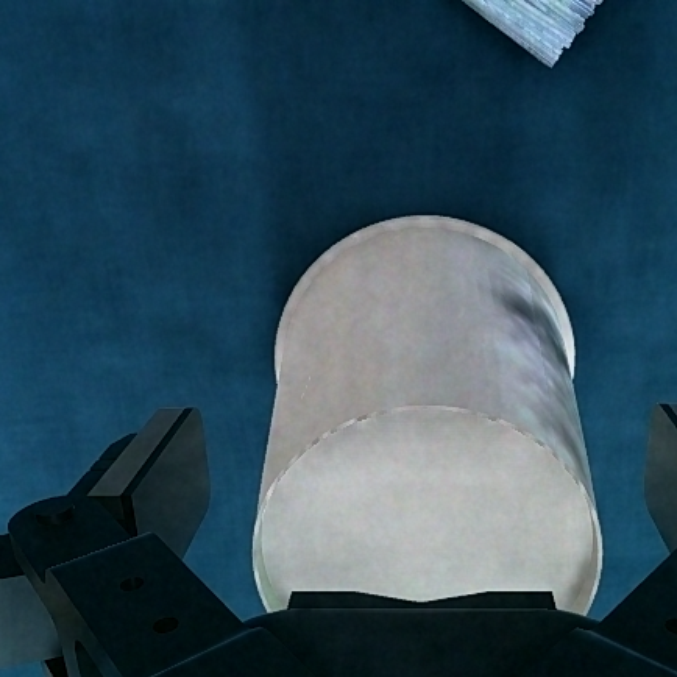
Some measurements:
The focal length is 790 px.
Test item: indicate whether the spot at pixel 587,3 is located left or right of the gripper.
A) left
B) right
B

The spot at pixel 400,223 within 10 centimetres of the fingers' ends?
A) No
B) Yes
B

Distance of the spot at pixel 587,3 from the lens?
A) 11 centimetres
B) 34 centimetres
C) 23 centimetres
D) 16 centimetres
D

